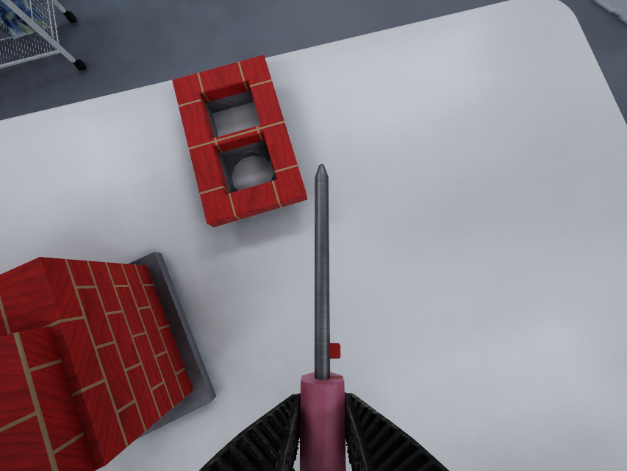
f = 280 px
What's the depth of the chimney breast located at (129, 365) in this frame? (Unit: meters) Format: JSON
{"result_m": 0.172}
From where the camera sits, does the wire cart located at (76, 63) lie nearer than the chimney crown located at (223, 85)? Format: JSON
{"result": false}
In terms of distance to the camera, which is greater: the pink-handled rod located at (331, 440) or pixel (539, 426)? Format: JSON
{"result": "pixel (539, 426)"}
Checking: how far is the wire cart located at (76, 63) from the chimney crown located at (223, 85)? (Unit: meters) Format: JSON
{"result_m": 1.389}
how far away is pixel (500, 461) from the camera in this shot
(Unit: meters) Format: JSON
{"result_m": 0.215}
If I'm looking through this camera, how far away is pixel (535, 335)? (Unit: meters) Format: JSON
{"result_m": 0.229}
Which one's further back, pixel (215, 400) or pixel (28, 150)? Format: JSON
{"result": "pixel (28, 150)"}
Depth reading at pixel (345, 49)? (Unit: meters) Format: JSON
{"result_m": 0.276}
